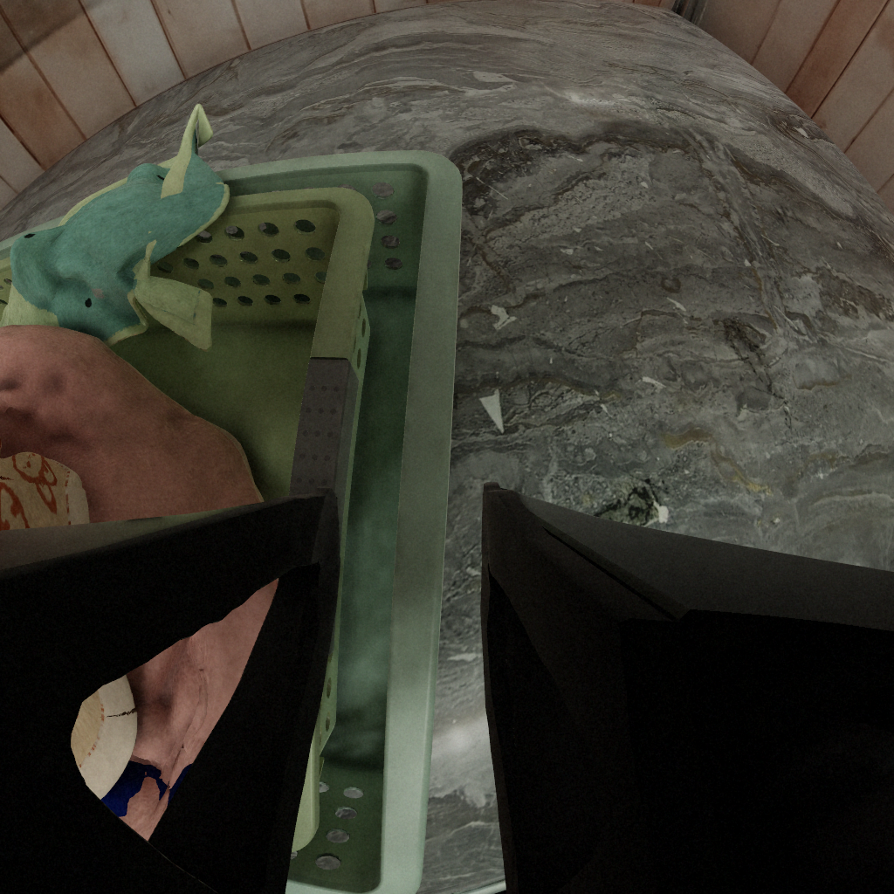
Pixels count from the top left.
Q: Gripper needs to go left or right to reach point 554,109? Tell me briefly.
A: Point 554,109 lies to the gripper's right.
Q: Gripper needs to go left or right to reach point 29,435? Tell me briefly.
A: Point 29,435 lies to the gripper's left.
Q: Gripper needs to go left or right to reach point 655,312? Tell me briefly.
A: Point 655,312 lies to the gripper's right.
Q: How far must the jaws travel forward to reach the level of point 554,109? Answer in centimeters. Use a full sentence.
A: In the pointing direction, the distance still to close between the jaws and point 554,109 is 26.2 cm.
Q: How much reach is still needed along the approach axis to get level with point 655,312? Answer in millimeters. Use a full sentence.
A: Projected onto the approach axis, the distance from the fingertips to point 655,312 comes to 159 mm.
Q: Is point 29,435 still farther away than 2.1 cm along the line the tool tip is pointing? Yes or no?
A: Yes
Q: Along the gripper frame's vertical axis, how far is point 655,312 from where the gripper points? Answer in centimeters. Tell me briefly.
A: You'd move 3.4 cm up.
